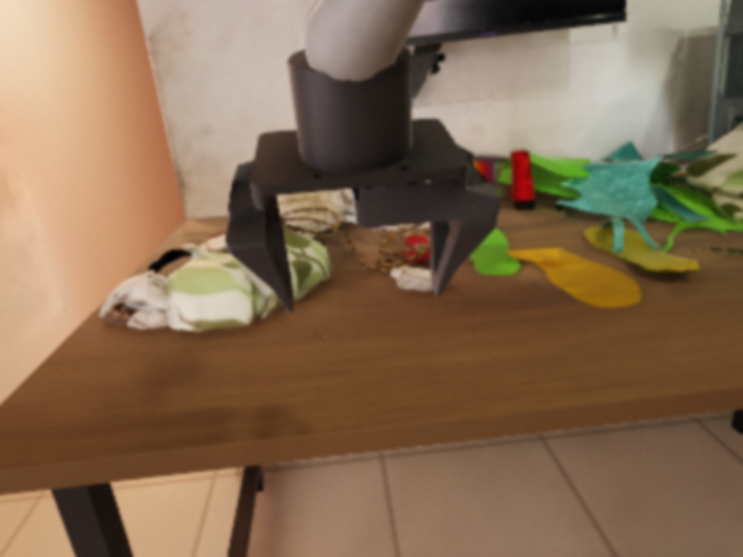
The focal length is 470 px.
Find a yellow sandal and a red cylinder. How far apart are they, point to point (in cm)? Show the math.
Yellow sandal: pixel (623, 248), depth ≈ 72.2 cm
Red cylinder: pixel (526, 189), depth ≈ 95.4 cm
Difference in the image plane ≈ 13.6 cm
Depth difference = 95.4 - 72.2 = 23.2 cm
Straight-line distance = √(difference in the image plane² + depth difference²) = √(13.6² + 23.2²) = 26.9 cm
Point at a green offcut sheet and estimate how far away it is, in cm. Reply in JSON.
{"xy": [662, 173], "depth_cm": 95.5}
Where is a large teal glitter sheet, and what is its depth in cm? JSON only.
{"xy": [613, 199], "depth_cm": 88.0}
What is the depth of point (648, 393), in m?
0.41
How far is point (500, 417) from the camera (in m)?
0.40
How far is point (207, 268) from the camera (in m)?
0.60
